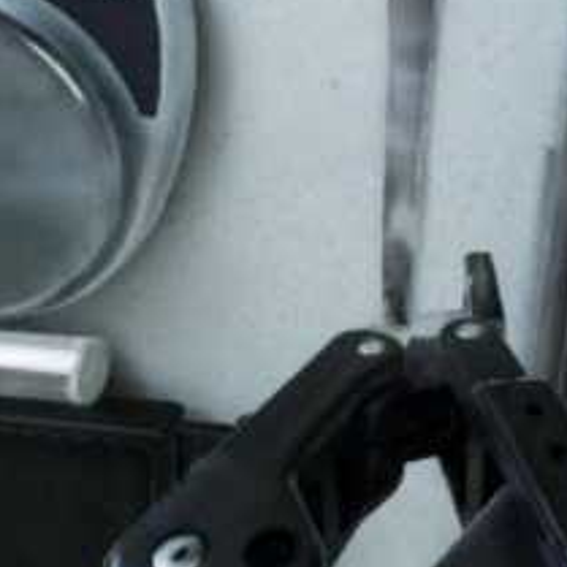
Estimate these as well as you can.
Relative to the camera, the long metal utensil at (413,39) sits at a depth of 25.5 cm.
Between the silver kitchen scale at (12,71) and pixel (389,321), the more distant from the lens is pixel (389,321).
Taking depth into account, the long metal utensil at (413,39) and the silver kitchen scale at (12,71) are 14.9 cm apart.
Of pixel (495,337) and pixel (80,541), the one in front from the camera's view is pixel (495,337).
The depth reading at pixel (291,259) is 31.4 cm.
